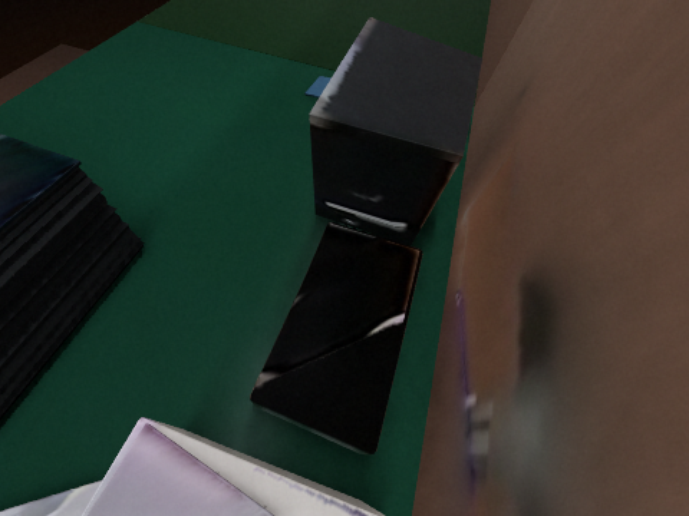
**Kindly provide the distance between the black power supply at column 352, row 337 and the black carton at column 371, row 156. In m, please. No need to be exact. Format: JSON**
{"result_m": 0.21}

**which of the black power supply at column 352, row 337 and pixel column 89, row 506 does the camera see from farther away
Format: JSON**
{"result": "black power supply at column 352, row 337"}

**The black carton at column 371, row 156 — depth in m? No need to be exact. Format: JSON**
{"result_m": 0.35}

